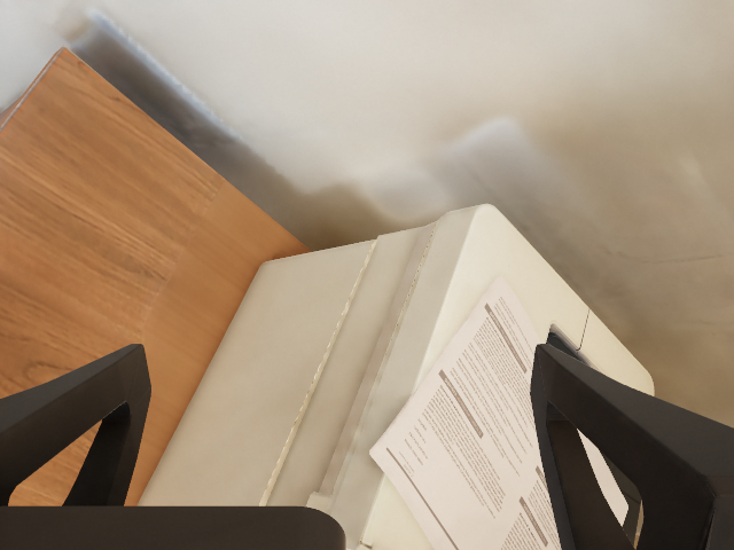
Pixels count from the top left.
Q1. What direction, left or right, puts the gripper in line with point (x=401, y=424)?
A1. right

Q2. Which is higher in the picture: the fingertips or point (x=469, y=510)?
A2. the fingertips

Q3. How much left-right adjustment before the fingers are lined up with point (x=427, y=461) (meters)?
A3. 0.050 m to the right

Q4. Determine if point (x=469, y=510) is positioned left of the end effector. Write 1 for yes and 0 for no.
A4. 0

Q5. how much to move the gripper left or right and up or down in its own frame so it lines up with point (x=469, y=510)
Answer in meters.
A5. 0.084 m to the right; 0.318 m down

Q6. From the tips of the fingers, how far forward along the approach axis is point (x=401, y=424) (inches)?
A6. roughly 10.0 in

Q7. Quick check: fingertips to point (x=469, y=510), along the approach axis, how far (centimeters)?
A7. roughly 25.3 cm

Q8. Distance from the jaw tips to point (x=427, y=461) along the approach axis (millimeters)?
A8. roughly 251 mm

